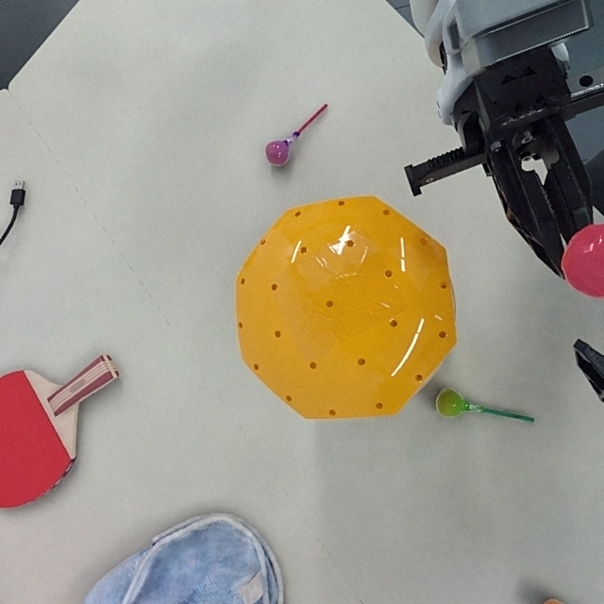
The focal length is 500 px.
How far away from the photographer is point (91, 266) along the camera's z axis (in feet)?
2.02

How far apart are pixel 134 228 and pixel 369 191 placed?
11.14 inches

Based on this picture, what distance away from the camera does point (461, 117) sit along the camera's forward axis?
257mm

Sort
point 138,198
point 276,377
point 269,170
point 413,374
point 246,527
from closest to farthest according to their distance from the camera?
point 413,374 < point 276,377 < point 246,527 < point 269,170 < point 138,198

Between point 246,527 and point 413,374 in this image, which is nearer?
point 413,374

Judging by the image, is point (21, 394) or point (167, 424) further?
point (21, 394)

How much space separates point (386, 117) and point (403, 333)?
0.32 metres

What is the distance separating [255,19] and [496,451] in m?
0.54

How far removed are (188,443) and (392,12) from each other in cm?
51.8

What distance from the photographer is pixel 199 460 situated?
555 mm

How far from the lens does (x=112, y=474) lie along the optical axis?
1.911 ft

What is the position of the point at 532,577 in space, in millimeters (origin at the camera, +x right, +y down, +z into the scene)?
(210, 250, 457)

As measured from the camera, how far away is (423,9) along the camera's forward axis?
0.28 metres

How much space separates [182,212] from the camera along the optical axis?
1.925 feet

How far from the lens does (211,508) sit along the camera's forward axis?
54.6cm

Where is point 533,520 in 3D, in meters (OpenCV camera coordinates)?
(0.212, 0.200, 0.461)

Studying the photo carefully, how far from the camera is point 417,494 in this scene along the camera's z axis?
0.49 m
